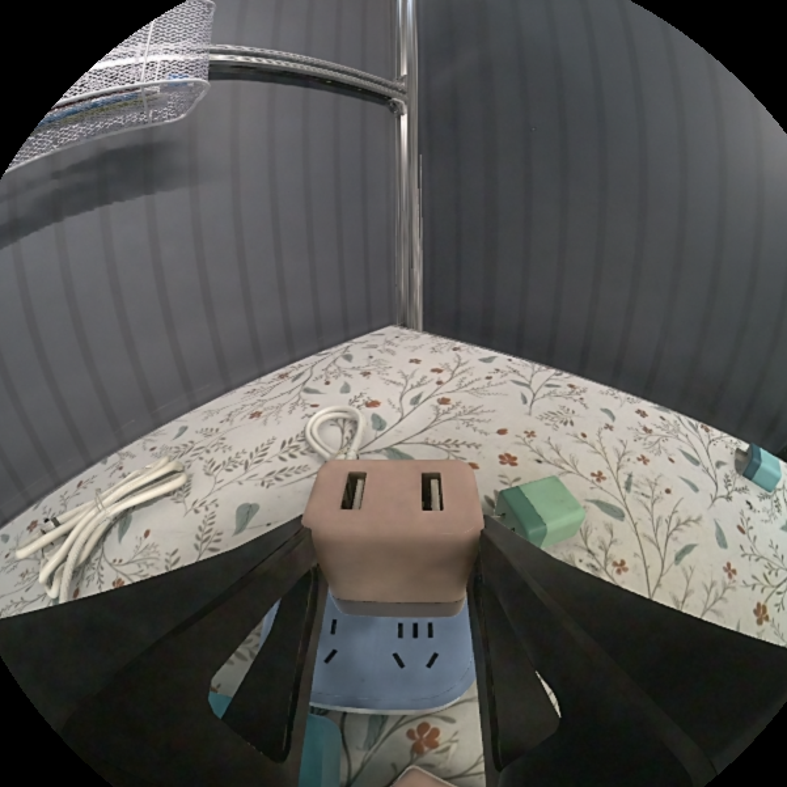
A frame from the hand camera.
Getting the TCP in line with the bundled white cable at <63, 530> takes 25.8 cm to the left and 6.9 cm down.
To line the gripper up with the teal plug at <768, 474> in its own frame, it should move 36.5 cm to the right and 5.7 cm down.
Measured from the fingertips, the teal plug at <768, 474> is 37.8 cm away.
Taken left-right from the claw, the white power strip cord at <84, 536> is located 24.0 cm to the left.
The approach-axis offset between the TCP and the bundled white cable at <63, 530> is 3.3 cm.
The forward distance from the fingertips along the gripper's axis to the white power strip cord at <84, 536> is 4.2 cm.
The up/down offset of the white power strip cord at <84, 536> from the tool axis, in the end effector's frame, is 7.5 cm down.
